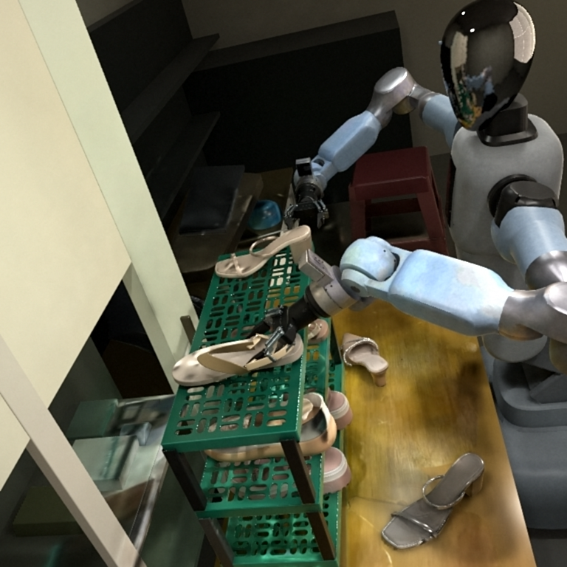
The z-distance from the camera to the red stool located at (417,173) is 252.0 cm.
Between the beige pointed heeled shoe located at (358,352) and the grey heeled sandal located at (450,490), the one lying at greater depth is the beige pointed heeled shoe.
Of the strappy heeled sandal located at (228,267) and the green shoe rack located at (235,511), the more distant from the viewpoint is the strappy heeled sandal.
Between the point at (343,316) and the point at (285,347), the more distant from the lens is the point at (343,316).
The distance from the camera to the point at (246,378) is 110.8 cm.
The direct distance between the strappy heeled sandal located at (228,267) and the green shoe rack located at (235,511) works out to 56.8 cm.
